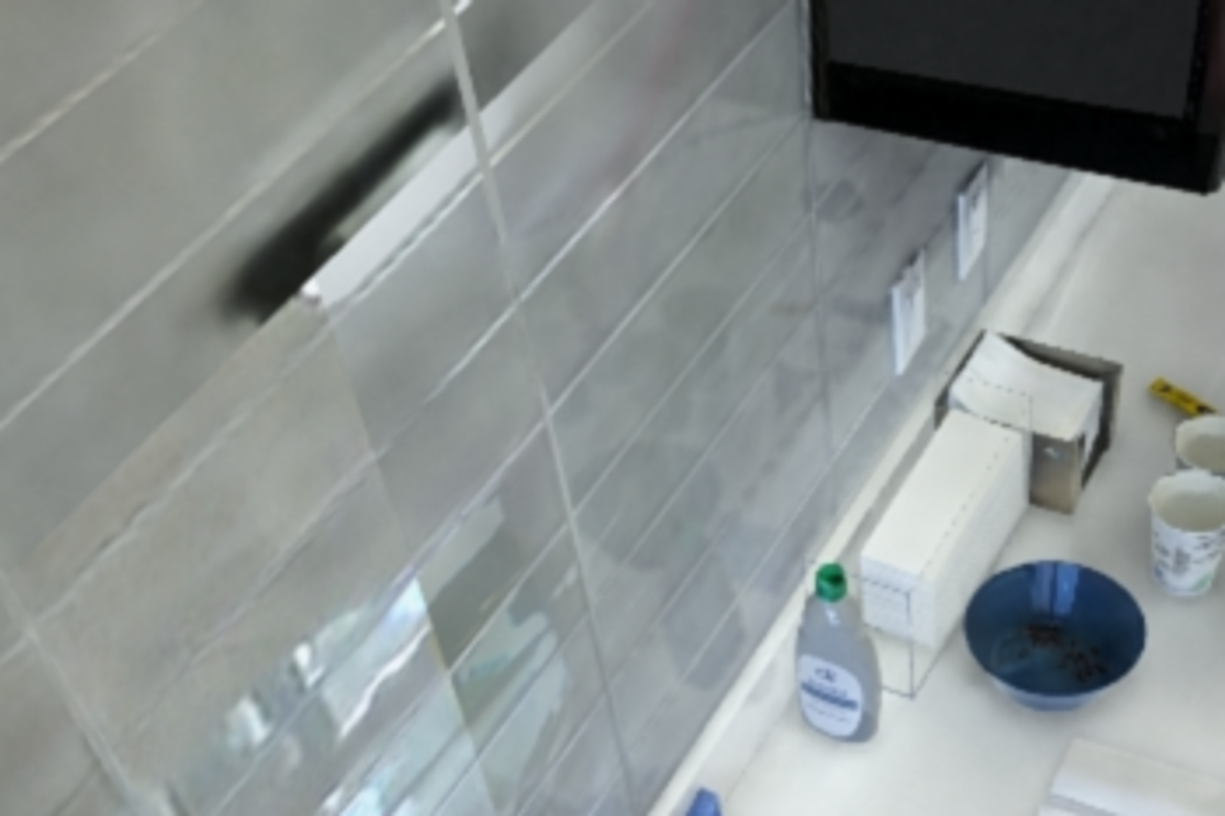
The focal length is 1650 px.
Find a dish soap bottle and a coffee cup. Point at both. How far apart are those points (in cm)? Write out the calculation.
Dish soap bottle: pixel (824, 695), depth ~ 163.4 cm
Coffee cup: pixel (1202, 523), depth ~ 173.6 cm
Gap across the image ~ 44.6 cm
Depth gap = 173.6 - 163.4 = 10.2 cm
Distance = sqrt(gap across the image**2 + depth gap**2) = sqrt(44.6**2 + 10.2**2) = 45.8 cm
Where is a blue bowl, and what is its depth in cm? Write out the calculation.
Pixel: (1055, 590)
Edge pixels: (999, 574), (1111, 686)
Apparent size = sqrt((1111 - 999)**2 + (686 - 574)**2) = 158 px
Actual size ~ 15.7 cm
Distance = focal length * actual size / apparent size = 1650 * 15.7 / 158 = 164.0 cm
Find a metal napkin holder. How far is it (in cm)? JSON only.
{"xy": [1055, 485], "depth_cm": 181.6}
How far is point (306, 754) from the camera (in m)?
1.03
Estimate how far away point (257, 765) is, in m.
0.99
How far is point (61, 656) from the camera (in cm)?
82.0
